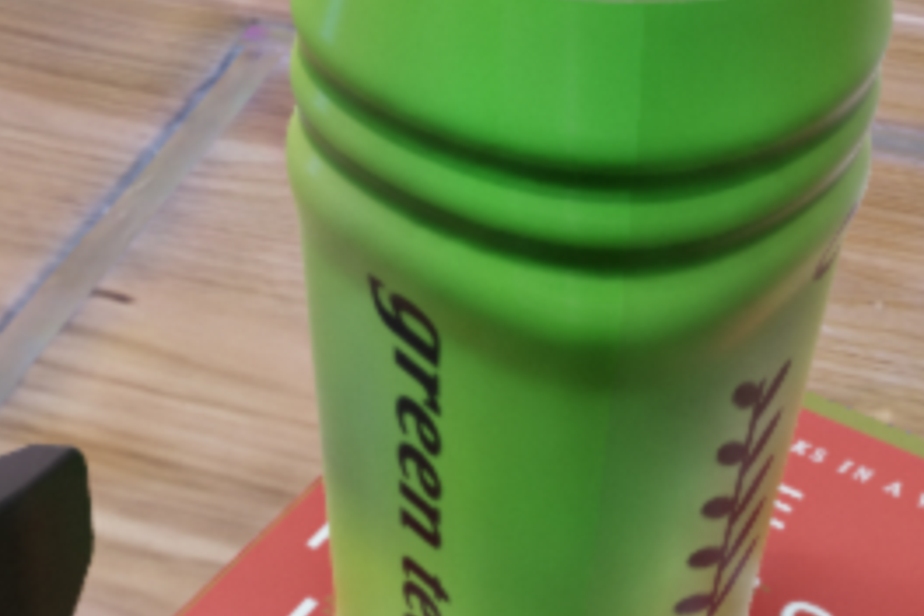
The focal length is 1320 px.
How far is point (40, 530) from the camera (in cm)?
9.8
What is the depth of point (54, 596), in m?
0.102
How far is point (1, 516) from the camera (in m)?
0.091
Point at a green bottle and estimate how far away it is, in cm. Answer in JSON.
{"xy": [628, 243], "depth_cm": 12.8}
